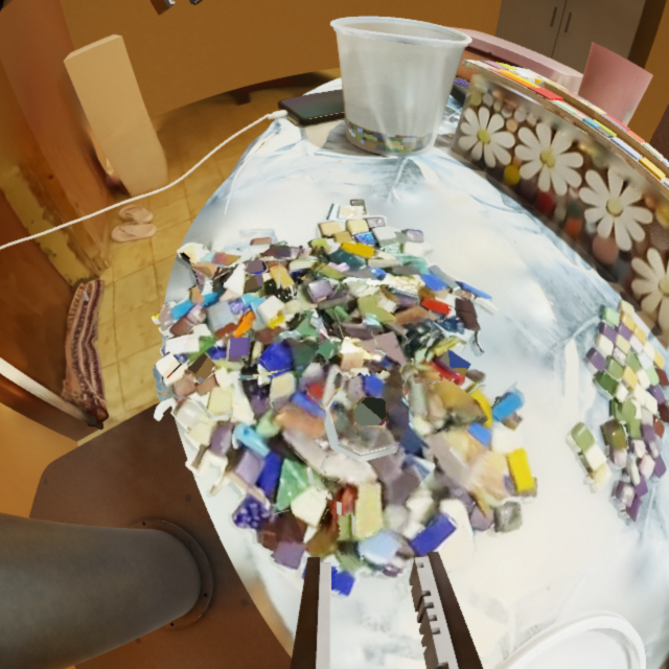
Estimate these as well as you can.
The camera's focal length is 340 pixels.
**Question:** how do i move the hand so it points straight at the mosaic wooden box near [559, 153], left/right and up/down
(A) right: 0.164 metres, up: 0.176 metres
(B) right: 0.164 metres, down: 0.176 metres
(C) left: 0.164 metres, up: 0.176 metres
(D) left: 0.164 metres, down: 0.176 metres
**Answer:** A

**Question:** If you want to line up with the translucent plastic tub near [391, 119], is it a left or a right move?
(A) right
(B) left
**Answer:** A

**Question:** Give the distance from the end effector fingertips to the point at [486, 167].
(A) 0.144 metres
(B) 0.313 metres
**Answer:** B

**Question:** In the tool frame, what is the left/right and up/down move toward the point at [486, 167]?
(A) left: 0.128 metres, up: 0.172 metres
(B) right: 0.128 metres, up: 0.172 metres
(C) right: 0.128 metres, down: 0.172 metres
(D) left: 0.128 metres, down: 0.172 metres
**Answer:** B

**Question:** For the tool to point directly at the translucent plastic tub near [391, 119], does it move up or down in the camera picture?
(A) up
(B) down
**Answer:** A

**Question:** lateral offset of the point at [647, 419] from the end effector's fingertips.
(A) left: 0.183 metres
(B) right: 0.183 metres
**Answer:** B

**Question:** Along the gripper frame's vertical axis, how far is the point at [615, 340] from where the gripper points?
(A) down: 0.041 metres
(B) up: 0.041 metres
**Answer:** B

